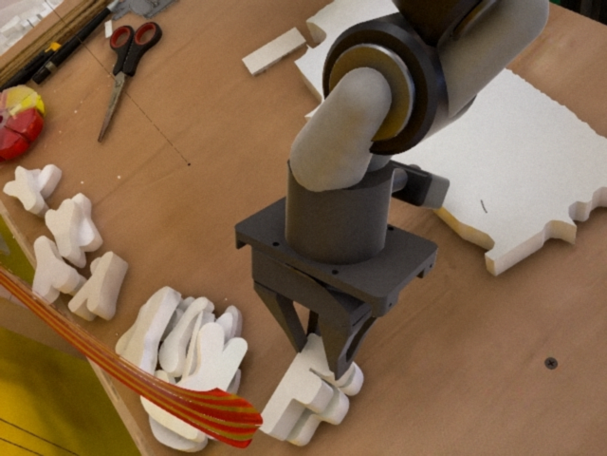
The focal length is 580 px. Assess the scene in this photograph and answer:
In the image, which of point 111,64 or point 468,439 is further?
point 111,64

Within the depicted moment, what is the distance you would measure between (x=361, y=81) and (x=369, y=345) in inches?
9.28

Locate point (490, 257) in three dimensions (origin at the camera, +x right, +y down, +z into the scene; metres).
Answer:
(0.126, 0.020, 0.392)

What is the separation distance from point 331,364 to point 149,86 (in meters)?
0.409

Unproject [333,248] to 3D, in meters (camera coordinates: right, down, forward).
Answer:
(0.016, 0.011, 0.303)

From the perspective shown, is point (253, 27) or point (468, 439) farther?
point (253, 27)

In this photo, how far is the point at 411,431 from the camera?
1.257ft

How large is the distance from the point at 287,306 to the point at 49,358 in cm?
37.0

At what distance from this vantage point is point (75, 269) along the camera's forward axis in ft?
1.788

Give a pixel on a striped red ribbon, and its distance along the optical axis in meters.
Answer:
(215, 390), 0.306 meters

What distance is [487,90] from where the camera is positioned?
0.455m

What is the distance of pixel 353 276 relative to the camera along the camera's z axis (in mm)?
300

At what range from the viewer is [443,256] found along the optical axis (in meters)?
0.433

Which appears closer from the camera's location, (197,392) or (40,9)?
(197,392)

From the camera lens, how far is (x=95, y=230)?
0.552 meters

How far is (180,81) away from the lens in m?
0.621

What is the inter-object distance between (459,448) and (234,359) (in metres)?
0.166

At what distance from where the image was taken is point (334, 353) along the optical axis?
339 millimetres
